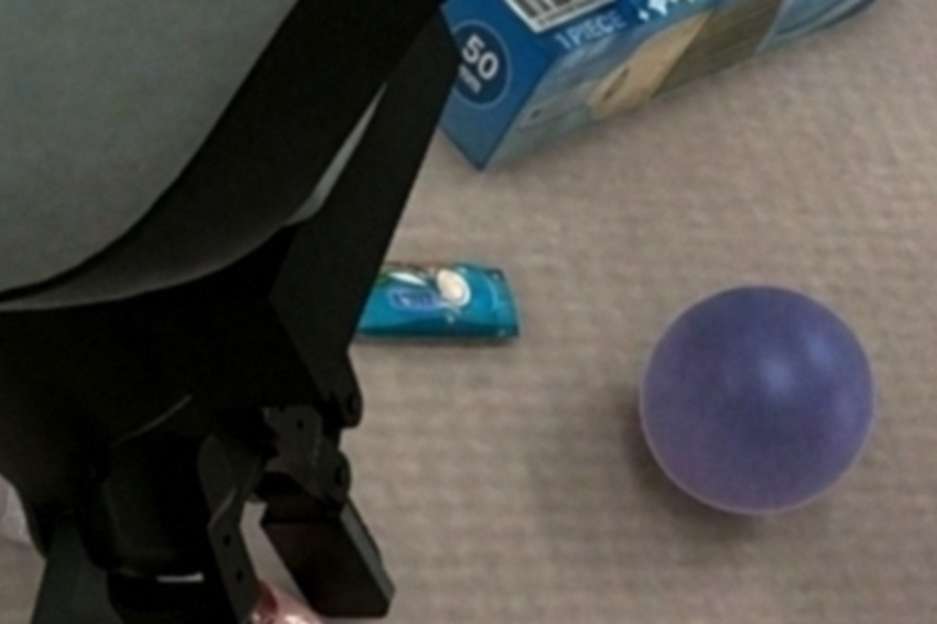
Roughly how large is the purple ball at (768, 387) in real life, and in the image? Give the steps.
True span ≈ 6.2 cm
Endpoints: (675, 481), (839, 317)
Apparent span = √((839 − 675)² + (481 − 317)²) = 232 px
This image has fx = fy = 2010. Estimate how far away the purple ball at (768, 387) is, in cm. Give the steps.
Depth = focal length × true span / apparent span = 2010 × 6.2 / 232 = 53.7 cm
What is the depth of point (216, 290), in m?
0.325
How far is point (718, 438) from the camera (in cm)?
53.9
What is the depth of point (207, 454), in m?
0.412
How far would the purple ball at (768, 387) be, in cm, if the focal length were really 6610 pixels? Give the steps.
Depth = focal length × true span / apparent span = 6610 × 6.2 / 232 = 176.6 cm
